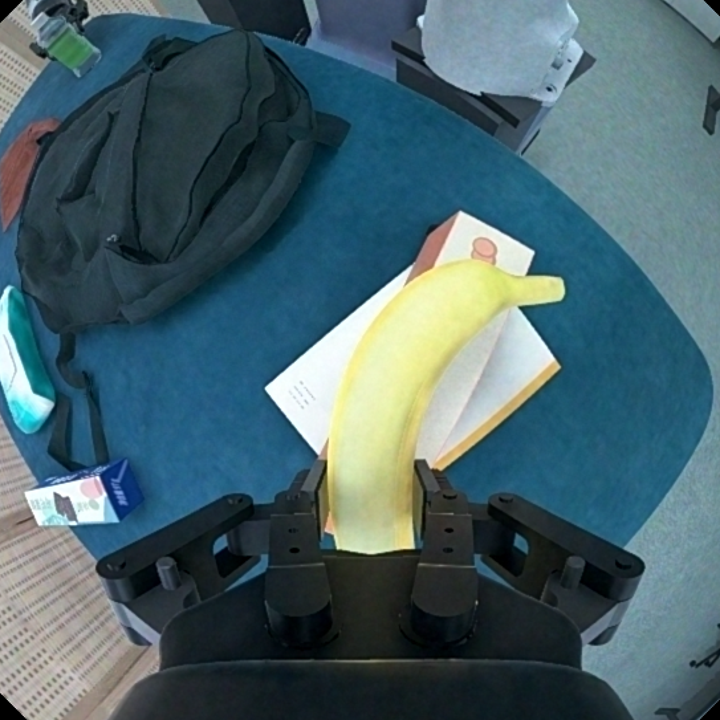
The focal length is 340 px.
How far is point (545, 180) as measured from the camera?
0.26 meters

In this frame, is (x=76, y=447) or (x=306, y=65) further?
(x=76, y=447)

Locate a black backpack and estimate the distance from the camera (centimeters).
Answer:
(158, 141), 24.5 centimeters

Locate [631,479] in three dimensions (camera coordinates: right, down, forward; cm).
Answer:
(28.0, 12.4, 25.7)

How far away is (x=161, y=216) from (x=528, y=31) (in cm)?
36.8

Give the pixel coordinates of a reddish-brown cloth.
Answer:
[15,199]

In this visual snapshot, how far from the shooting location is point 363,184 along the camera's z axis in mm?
276

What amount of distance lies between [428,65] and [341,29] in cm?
30.0

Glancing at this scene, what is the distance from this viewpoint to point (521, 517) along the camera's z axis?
8.6cm

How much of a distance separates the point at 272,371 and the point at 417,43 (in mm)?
382

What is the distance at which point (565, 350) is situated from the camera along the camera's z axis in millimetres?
263

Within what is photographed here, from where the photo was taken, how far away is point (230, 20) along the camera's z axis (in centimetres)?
36.3

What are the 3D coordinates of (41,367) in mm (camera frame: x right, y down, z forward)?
(-419, 11, 309)

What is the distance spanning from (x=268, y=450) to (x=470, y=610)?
26.7cm

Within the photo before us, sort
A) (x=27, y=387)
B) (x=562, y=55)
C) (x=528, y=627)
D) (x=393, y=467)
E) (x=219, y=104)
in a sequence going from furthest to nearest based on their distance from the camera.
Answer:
(x=27, y=387) → (x=562, y=55) → (x=219, y=104) → (x=393, y=467) → (x=528, y=627)

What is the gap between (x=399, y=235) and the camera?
10.81 inches

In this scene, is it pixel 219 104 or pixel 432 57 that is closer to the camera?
pixel 219 104

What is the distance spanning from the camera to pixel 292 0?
14.59 inches

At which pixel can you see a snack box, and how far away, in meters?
(64,499), 0.265 meters

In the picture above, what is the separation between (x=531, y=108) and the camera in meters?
0.24

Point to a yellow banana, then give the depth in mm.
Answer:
[378, 420], 118 mm
